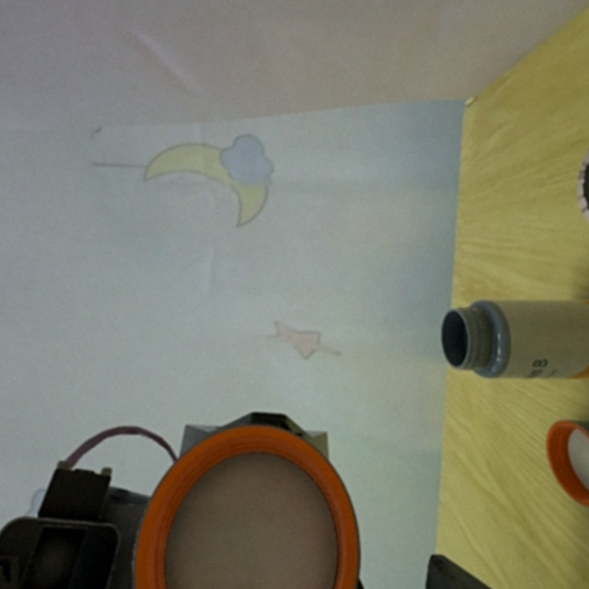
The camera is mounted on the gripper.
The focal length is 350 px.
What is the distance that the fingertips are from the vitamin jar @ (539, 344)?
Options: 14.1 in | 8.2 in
8.2 in
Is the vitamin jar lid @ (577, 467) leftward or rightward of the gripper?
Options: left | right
right
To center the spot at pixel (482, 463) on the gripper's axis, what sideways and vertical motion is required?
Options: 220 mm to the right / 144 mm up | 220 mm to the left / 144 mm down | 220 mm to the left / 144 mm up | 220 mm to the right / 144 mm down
220 mm to the right / 144 mm down
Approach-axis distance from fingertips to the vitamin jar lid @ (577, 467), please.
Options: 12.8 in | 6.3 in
6.3 in
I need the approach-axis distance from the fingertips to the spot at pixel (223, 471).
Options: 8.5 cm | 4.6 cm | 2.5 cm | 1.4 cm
2.5 cm
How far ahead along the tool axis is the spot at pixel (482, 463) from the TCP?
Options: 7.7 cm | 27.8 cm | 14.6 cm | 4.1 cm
27.8 cm
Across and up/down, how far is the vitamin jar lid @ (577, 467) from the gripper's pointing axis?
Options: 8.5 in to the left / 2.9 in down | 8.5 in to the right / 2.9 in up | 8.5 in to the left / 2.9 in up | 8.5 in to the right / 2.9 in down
8.5 in to the right / 2.9 in down
